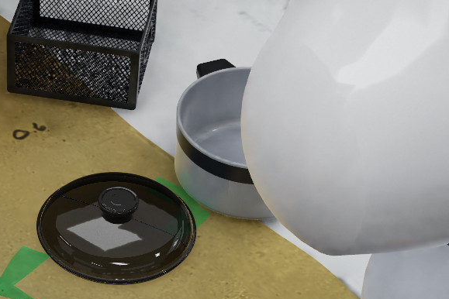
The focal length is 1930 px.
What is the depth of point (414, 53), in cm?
75.1
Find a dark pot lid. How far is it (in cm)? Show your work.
Location: (151, 224)
Endpoints: (36, 228), (196, 228)
Size in the image = 196 - 36 = 160 px
Real size ~ 12.3 cm
Distance = focal length * real size / size in the image = 1930 * 12.3 / 160 = 148.4 cm
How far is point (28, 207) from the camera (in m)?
1.515
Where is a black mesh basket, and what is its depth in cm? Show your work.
Location: (33, 17)
Endpoints: (6, 45), (149, 55)
Size in the image = sqrt((149 - 6)**2 + (55 - 45)**2) = 143 px
Real size ~ 12.6 cm
Distance = focal length * real size / size in the image = 1930 * 12.6 / 143 = 170.1 cm
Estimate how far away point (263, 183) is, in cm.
77.9
